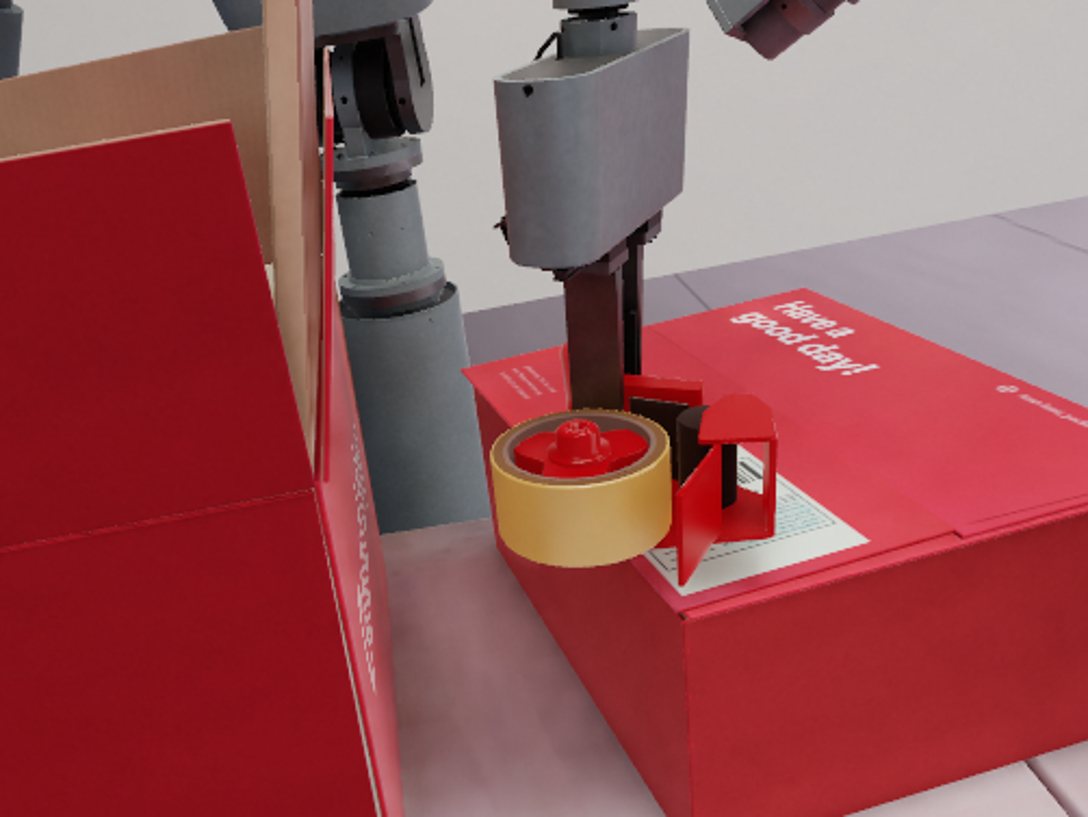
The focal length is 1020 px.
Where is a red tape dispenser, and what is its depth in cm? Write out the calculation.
Position in the image: (633, 490)
Endpoints: (498, 437), (775, 515)
Size in pixels = √((775 - 498)² + (515 - 437)²) = 288 px
Actual size ≈ 14.2 cm
Distance from the camera = focal length × actual size / size in pixels = 1020 × 14.2 / 288 = 50.3 cm
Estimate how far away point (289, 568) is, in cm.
45.2
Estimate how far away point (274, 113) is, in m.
0.365
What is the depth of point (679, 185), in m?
0.557
